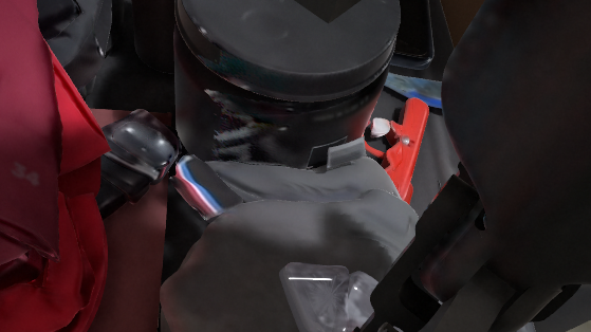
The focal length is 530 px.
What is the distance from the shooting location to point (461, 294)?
0.370 ft

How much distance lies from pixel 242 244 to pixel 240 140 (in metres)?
0.061

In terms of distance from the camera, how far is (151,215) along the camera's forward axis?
294 millimetres

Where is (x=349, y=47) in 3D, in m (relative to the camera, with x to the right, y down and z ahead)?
(0.026, -0.057, 0.258)

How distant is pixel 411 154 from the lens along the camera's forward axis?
36.7 centimetres

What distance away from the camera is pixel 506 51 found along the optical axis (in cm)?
9.4

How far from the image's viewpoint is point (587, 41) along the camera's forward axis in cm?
7.9

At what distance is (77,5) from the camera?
1.034 ft

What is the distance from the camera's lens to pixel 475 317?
11.1cm

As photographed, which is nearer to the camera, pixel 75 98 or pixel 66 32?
pixel 75 98

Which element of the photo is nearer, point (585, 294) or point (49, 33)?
point (49, 33)

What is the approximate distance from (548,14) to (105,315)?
0.240m

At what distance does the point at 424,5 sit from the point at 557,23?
1.316 ft

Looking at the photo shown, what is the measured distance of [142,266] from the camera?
0.908 feet

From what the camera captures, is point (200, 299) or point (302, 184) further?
point (302, 184)

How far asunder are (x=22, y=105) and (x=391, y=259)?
18.6 cm

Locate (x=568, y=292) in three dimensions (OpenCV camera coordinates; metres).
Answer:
(0.065, 0.030, 0.126)
